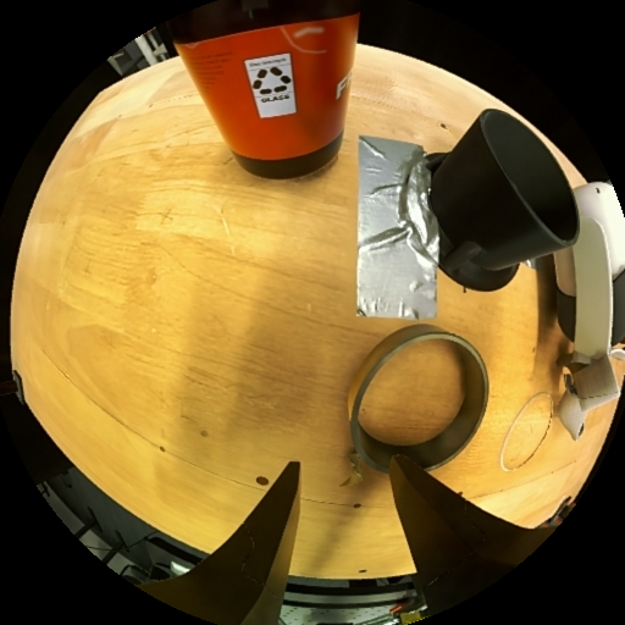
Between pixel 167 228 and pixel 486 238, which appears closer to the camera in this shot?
pixel 486 238

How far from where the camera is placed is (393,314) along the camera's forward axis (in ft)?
0.39

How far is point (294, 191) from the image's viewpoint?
119mm

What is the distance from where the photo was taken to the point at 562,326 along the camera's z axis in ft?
0.32

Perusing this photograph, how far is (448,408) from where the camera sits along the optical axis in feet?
0.38

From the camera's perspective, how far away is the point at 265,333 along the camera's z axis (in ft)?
0.39

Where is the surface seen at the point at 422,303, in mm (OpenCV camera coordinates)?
(63, -5, 117)

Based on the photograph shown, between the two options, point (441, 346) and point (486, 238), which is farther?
point (441, 346)

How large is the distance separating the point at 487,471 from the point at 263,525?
0.20 metres

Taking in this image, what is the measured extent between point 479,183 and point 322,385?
0.413 feet

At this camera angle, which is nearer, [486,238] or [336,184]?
[486,238]

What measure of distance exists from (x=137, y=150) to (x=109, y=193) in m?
0.05

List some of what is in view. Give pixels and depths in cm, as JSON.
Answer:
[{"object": "black holder", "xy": [470, 198], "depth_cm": 7.6}]

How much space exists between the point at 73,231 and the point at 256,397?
247 mm

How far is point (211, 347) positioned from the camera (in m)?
0.12

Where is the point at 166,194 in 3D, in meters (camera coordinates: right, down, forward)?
(-0.104, -0.084, 0.121)

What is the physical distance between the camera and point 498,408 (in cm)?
11.5

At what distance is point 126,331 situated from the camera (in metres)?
0.12
